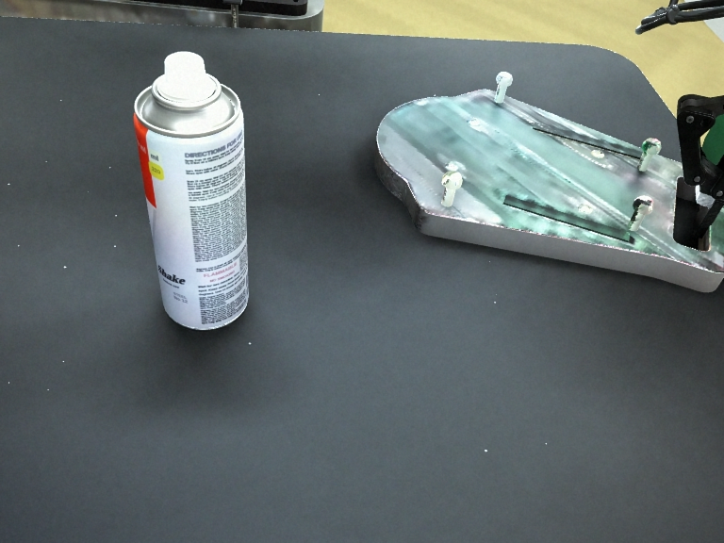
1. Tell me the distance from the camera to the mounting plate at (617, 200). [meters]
0.515 m.
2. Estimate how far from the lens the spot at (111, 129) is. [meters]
0.552 m.
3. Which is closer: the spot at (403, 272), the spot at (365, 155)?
The spot at (403, 272).
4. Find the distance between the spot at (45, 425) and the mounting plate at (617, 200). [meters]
0.412 m.
